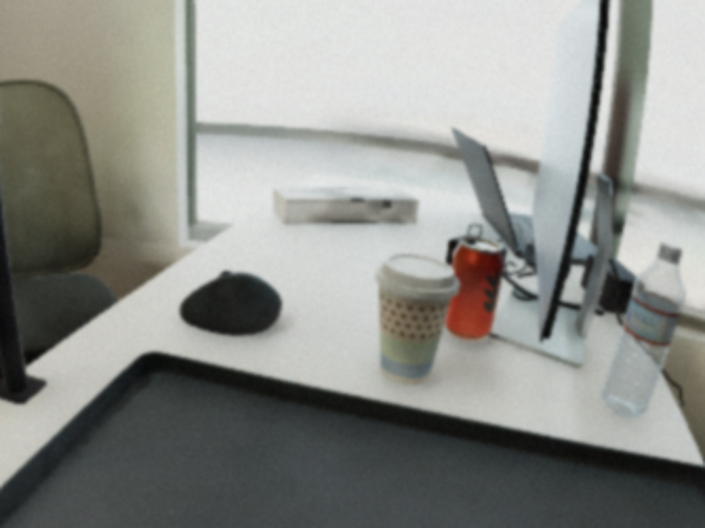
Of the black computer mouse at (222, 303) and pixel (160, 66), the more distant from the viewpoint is pixel (160, 66).
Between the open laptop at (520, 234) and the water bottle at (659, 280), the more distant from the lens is the open laptop.
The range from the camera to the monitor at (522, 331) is 78.0 centimeters.
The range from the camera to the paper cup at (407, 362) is 61.0 centimeters.
